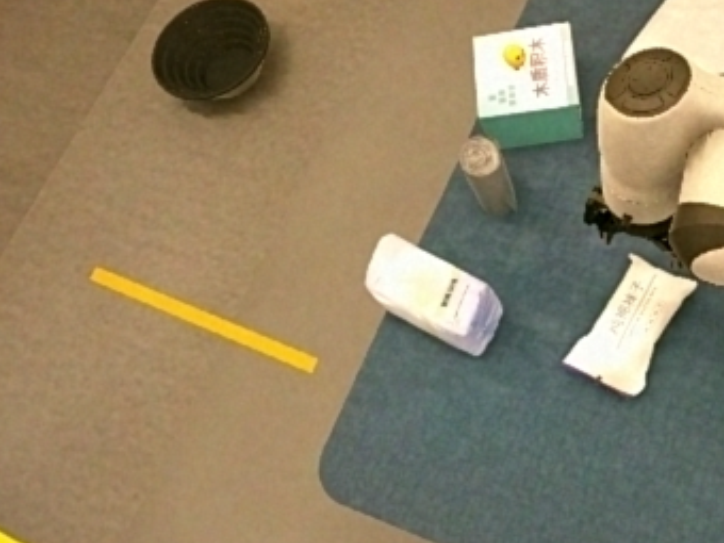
Measured from the camera, the black basin near <252, 35> is two hundred forty-seven centimetres away.
The photo places the spot at <154, 214> at a depth of two hundred thirty-nine centimetres.
When the spot at <277, 103> and the spot at <139, 514> are compared by camera distance, the farther is the spot at <277, 103>.
Taking depth into account, the spot at <665, 220> and the white printed bag near <627, 350> are thirty centimetres apart.
In the real scene, the black basin near <252, 35> and the spot at <139, 514> are separated by one hundred fifty-six centimetres, point to point.
In the comparison between the spot at <290, 35> and the white printed bag near <627, 350>, the closer to the camera is the white printed bag near <627, 350>.
